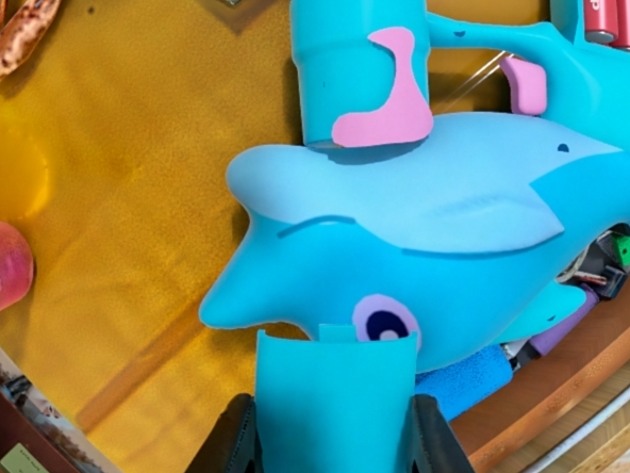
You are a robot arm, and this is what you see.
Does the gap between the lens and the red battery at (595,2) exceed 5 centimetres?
yes

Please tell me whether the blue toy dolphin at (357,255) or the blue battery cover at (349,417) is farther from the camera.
the blue toy dolphin

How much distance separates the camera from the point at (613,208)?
around 13.0 centimetres

